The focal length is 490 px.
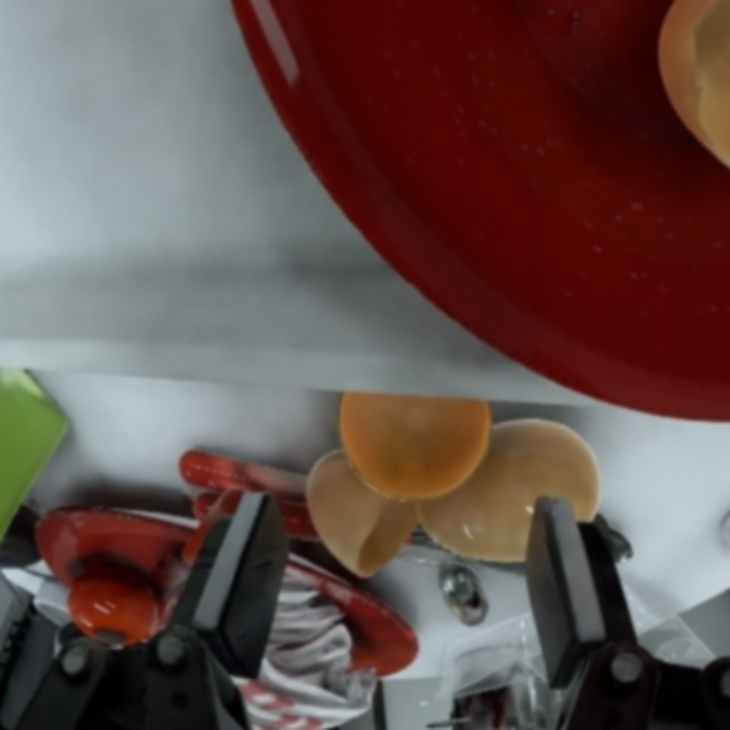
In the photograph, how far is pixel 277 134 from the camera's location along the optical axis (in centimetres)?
10.9

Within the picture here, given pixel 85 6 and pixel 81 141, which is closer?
pixel 85 6

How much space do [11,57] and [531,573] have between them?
0.191 meters

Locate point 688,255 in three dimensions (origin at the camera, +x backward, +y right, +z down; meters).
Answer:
(-0.088, 0.069, -0.025)

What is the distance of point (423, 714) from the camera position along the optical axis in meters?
0.661

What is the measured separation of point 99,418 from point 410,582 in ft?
0.586

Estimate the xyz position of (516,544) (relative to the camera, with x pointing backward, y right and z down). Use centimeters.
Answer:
(-13.5, 4.4, 5.3)

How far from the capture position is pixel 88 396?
18.8cm

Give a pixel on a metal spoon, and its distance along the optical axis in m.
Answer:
(463, 586), 0.233 m

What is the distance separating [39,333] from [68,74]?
0.075 meters

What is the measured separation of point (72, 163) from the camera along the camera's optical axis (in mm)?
118

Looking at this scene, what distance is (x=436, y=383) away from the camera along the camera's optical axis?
0.117m

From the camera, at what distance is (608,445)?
16.5 cm

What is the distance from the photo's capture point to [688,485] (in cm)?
17.5

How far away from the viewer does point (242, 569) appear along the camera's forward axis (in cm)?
8.6

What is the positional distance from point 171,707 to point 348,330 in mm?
89

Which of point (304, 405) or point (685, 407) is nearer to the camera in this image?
point (685, 407)

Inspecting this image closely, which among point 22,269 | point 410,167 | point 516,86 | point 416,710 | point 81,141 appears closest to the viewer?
point 410,167
